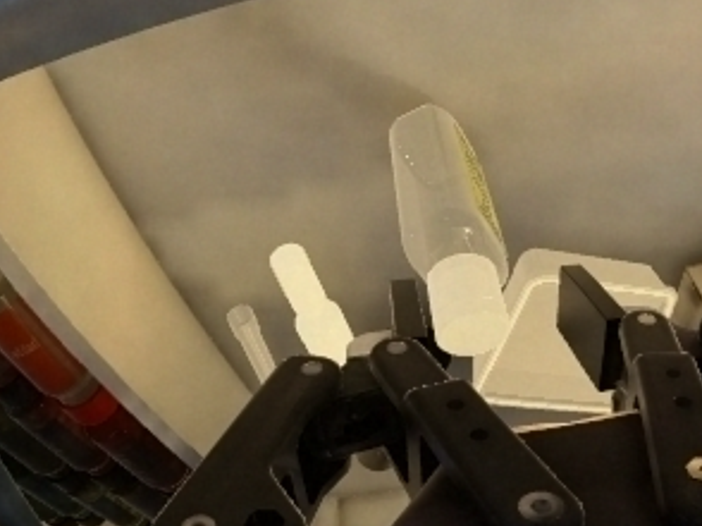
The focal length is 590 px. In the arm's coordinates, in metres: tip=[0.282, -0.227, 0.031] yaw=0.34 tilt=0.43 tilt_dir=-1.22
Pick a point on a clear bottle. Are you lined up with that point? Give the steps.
Clear bottle: pixel (433, 139)
Spot straight below the gripper: (480, 272)
Error right in the image ≈ -0.010 m
Error up in the image ≈ 0.017 m
Image right, in the arm's axes = (cos(yaw), sin(yaw)) = (cos(0.34), sin(0.34)) = (0.943, 0.333)
Image up, in the arm's axes = (-sin(yaw), cos(yaw)) = (-0.333, 0.943)
Move = error right × image right + error up × image up = -0.010 × (0.943, 0.333) + 0.017 × (-0.333, 0.943) = (-0.015, 0.013) m
Target = tip + move = (0.282, -0.227) + (-0.015, 0.013) = (0.267, -0.214) m
Distance to move = √((-0.015)² + 0.013²) = 0.01985 m
Lined up (within 0.02 m)? 0.01985 < 0.02, so yes
